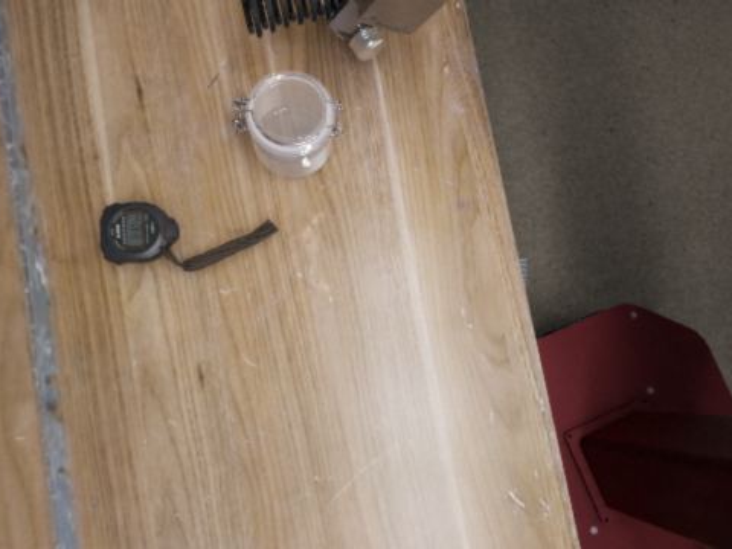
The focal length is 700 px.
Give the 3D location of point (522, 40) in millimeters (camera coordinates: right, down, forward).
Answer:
(389, -583, 1715)

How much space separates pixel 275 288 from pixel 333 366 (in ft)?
0.313

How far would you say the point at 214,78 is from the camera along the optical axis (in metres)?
0.728

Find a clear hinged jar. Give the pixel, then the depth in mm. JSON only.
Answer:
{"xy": [307, 110], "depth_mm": 635}

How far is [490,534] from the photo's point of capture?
2.192ft

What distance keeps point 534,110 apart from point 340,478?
4.123 feet

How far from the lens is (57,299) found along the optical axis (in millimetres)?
681

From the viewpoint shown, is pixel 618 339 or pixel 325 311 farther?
pixel 618 339

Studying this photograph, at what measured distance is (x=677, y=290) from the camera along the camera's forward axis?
1.632m

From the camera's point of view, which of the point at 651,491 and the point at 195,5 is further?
the point at 651,491

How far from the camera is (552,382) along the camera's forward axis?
1.251m

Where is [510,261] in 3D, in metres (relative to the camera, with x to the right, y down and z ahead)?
(0.150, -0.013, 0.716)

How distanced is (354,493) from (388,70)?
0.433m

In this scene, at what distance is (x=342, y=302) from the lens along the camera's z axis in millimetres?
697

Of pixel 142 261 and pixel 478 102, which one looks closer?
pixel 142 261

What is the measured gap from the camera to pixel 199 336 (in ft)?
2.241

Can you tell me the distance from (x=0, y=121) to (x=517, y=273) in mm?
533

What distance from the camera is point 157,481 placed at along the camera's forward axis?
25.92 inches
